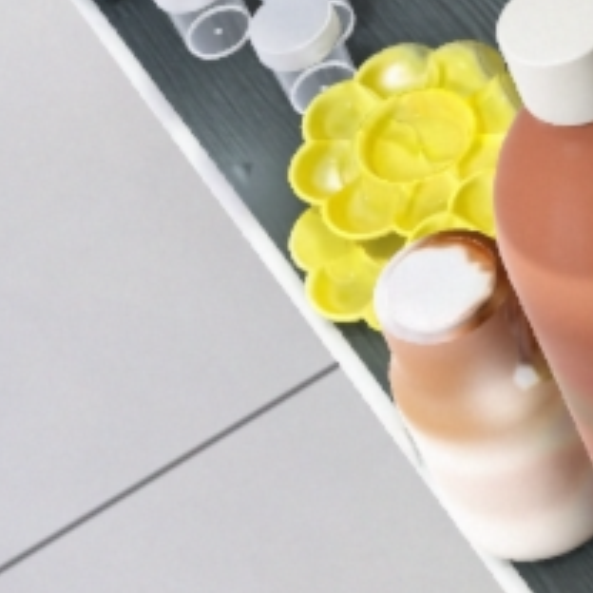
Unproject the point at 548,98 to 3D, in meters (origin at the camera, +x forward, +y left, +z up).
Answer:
(0.674, -0.058, 0.046)

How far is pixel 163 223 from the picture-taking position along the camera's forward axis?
4.401ft

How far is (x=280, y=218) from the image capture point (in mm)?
959

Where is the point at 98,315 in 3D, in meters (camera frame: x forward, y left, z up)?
(1.320, 0.089, -0.008)

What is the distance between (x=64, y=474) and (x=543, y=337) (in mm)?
567

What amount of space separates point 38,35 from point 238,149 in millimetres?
486

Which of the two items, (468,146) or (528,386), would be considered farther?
(468,146)

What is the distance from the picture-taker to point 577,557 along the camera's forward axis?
835mm

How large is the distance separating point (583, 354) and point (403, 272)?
85 millimetres

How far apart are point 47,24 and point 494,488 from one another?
27.41 inches

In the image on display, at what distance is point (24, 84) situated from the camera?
4.705 feet

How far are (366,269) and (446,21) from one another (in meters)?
0.11

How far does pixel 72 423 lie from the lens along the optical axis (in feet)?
4.21

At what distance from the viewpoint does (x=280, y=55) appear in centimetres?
95.5

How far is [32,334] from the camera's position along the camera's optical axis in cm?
132.6

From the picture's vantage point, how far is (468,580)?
1.16 m

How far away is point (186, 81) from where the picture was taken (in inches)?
39.99

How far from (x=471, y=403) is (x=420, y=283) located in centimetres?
3.5

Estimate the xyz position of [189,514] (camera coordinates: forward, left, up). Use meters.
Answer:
(1.229, 0.045, -0.092)
